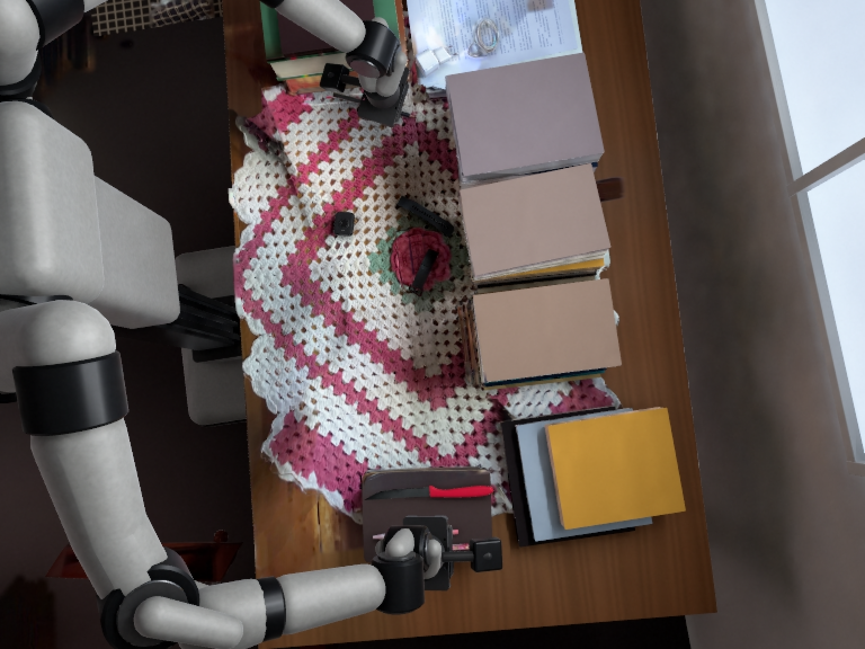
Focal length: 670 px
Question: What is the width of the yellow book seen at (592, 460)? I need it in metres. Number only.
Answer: 0.204

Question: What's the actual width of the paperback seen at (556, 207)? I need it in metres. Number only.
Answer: 0.141

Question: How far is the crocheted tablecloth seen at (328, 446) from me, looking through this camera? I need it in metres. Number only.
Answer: 1.186

